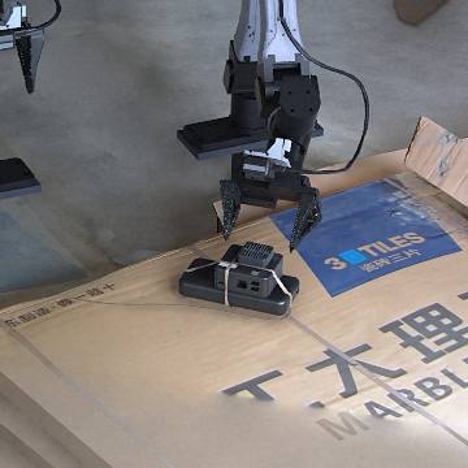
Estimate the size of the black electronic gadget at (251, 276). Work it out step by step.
Actual size ~ 15.6 cm
Endpoints: (190, 265), (298, 285)
Size in the image = sqrt((298 - 190)**2 + (285 - 265)**2) = 110 px
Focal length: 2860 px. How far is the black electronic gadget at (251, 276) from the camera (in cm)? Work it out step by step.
Distance from the camera = focal length * actual size / size in the image = 2860 * 15.6 / 110 = 405.6 cm
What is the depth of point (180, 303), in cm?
393.0
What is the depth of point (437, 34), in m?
4.93
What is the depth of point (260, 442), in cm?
365.5
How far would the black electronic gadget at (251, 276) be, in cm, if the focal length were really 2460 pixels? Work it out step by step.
Distance from the camera = focal length * actual size / size in the image = 2460 * 15.6 / 110 = 348.9 cm
